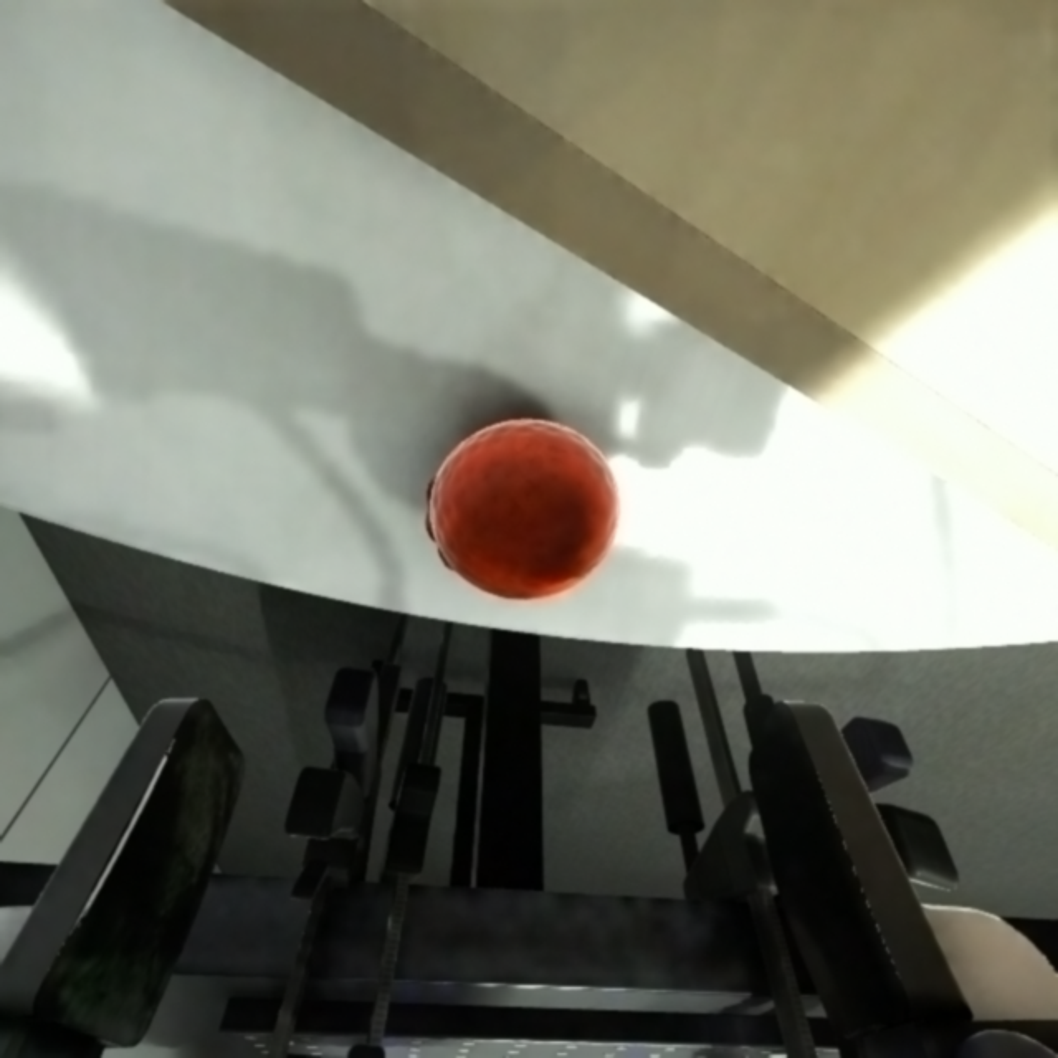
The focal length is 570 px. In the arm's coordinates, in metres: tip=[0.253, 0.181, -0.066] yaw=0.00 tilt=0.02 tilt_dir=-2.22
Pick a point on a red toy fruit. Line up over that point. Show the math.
Red toy fruit: at (521, 541)
Where the gripper would land: (504, 577)
Offset right in the picture ≈ 0.003 m
Offset up in the picture ≈ 0.011 m
Picture right, in the arm's axes = (cos(yaw), sin(yaw)) = (cos(0.00), sin(0.00)) = (1.000, 0.000)
Picture up, in the arm's axes = (-sin(yaw), cos(yaw)) = (0.000, 1.000)
Move = offset right · picture right + offset up · picture up = 0.003 · (1.000, 0.000) + 0.011 · (0.000, 1.000) = (0.003, 0.011) m
Target = tip + move = (0.253, 0.181) + (0.003, 0.011) = (0.256, 0.192) m
Distance to move = √(0.003² + 0.011²) = 0.011 m
Lined up before the move (within 0.02 m)? 0.011 < 0.02, so yes
